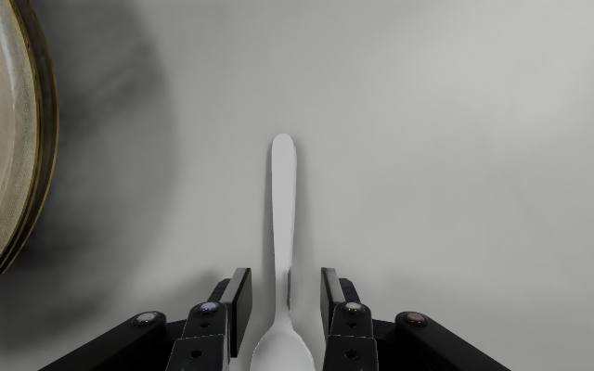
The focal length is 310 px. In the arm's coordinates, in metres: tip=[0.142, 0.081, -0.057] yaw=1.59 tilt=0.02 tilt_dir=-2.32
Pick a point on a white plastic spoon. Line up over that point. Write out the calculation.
White plastic spoon: pixel (272, 353)
Where the gripper would land: (287, 272)
Error right in the image ~ -0.009 m
Error up in the image ~ -0.051 m
Image right, in the arm's axes = (cos(yaw), sin(yaw)) = (cos(1.59), sin(1.59)) = (-0.019, 1.000)
Image up, in the arm's axes = (-sin(yaw), cos(yaw)) = (-1.000, -0.019)
Move = error right * image right + error up * image up = -0.009 * (-0.019, 1.000) + (-0.051) * (-1.000, -0.019) = (0.051, -0.008) m
Goal = tip + move = (0.142, 0.081) + (0.051, -0.008) = (0.193, 0.073) m
Distance to move = sqrt(0.051**2 + (-0.008)**2) = 0.052 m
Already lined up (within 0.02 m)? 0.052 >= 0.02, so no
